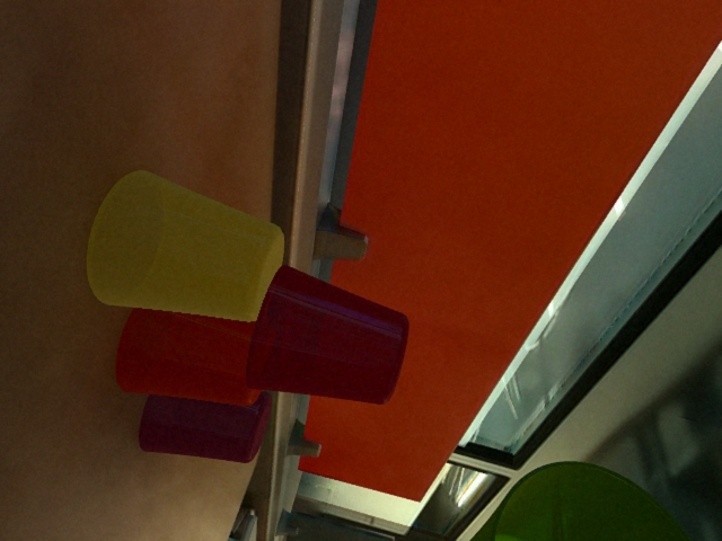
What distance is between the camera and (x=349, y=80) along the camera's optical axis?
2.530ft

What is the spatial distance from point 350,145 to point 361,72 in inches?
6.41

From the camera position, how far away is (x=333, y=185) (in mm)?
913

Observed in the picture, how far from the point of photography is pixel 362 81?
0.94 m

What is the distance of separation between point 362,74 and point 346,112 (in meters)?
0.13

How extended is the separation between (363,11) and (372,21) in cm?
13.8

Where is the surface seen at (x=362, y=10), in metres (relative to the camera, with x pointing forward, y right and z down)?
(0.725, 0.003, -0.387)

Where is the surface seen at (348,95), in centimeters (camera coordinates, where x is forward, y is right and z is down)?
(80.0, -2.1, -28.8)

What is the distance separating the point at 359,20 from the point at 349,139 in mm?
273

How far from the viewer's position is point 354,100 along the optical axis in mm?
902

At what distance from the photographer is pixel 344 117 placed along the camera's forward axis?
829 mm

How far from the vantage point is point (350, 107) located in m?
0.86

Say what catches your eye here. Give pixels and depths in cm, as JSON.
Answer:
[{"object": "yellow cup", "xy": [212, 254], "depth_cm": 23.7}, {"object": "crimson cup", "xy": [307, 310], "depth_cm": 26.2}]

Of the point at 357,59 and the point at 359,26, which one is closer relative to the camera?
the point at 359,26

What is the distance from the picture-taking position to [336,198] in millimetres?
1024

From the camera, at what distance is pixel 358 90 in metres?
0.91
